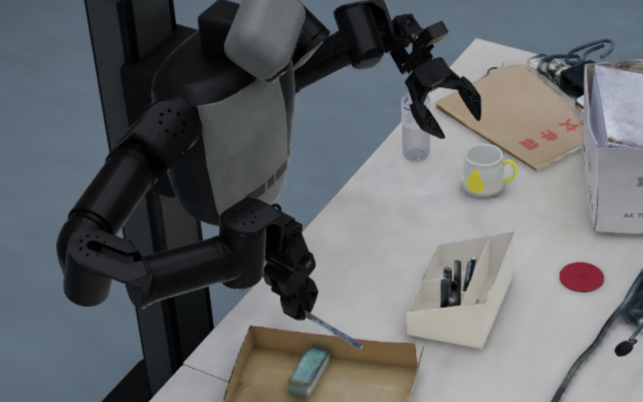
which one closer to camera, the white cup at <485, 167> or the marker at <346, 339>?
The marker

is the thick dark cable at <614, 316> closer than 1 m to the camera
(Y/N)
N

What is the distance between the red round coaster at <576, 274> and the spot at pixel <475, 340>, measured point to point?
About 0.30 m

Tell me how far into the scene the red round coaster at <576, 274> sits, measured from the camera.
About 3.07 m

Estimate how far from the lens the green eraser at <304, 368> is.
About 2.84 m

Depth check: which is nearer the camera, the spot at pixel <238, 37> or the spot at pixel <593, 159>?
The spot at pixel <238, 37>

